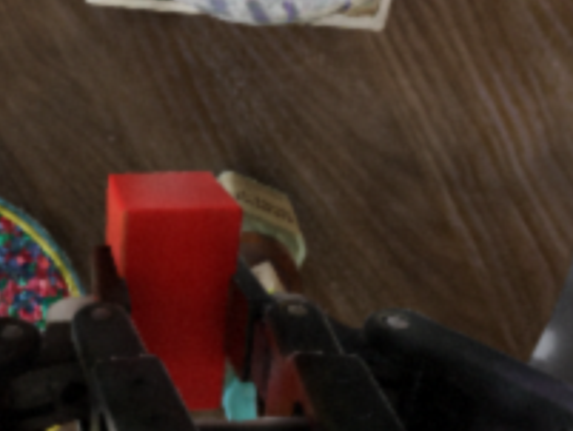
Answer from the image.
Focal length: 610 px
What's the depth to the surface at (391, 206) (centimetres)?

About 38.1 centimetres

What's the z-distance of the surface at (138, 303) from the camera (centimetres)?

About 14.6 centimetres

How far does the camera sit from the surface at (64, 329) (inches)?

About 4.8 inches

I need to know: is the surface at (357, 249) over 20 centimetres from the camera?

Yes

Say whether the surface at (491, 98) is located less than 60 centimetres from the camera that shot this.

Yes

